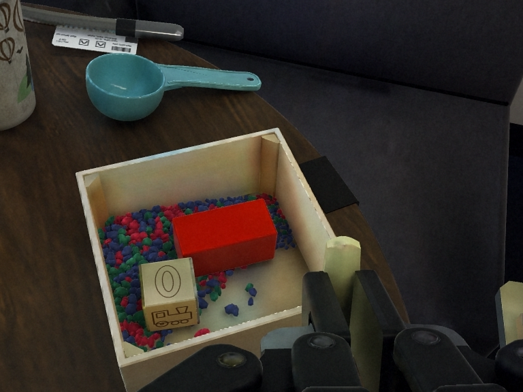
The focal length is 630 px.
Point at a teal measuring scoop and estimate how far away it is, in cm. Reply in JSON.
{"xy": [137, 84], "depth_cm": 50.9}
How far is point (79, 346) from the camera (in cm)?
37.1
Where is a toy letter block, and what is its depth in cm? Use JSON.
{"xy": [162, 311], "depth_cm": 35.1}
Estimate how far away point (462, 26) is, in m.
1.356
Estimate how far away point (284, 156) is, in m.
0.397
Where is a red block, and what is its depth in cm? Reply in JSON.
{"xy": [206, 239], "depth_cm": 37.4}
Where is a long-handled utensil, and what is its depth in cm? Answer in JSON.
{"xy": [93, 28], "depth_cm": 54.9}
